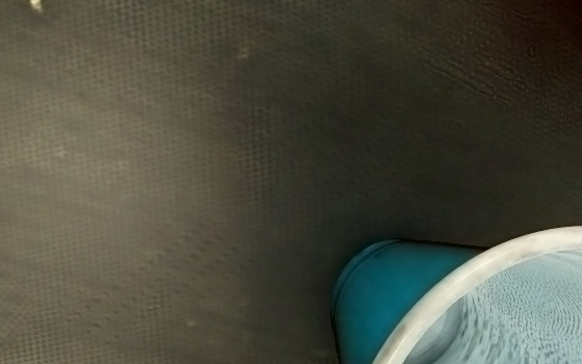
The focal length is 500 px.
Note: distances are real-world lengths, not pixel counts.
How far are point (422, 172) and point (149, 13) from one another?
13.0cm

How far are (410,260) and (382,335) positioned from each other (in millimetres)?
39

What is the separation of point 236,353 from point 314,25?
14.0 cm

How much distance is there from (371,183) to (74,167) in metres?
0.118

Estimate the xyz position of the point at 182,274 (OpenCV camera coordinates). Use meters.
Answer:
(-0.042, 0.037, 0.207)

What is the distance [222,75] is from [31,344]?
125mm

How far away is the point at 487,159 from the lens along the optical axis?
22.1cm

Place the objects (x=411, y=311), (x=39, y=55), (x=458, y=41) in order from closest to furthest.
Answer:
(x=411, y=311)
(x=39, y=55)
(x=458, y=41)

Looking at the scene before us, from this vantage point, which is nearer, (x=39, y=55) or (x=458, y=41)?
(x=39, y=55)

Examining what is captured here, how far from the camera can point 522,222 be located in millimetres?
225

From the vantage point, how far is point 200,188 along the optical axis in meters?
0.205

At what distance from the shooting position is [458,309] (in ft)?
0.711

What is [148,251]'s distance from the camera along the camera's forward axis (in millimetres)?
205

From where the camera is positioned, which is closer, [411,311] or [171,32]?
[411,311]

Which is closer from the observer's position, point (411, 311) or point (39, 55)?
point (411, 311)

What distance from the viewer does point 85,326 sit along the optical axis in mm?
203

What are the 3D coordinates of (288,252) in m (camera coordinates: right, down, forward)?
(0.000, 0.029, 0.212)

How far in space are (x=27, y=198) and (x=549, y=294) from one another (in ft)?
0.617

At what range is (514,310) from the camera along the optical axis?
17.8 cm

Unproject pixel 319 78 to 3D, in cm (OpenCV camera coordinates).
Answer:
(1.3, -4.4, 20.9)

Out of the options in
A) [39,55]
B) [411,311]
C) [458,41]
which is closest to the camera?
[411,311]

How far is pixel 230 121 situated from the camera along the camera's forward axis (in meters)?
0.205

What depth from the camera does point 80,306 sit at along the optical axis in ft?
0.665
